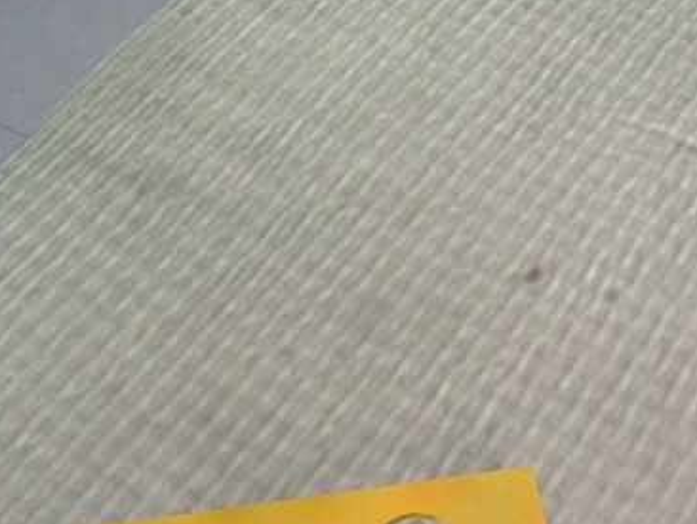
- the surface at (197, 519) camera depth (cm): 36.8
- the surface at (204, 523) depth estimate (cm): 36.7
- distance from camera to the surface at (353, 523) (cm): 36.5
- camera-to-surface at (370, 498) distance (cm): 36.9
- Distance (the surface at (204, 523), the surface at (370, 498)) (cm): 3.8
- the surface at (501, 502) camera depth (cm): 36.7
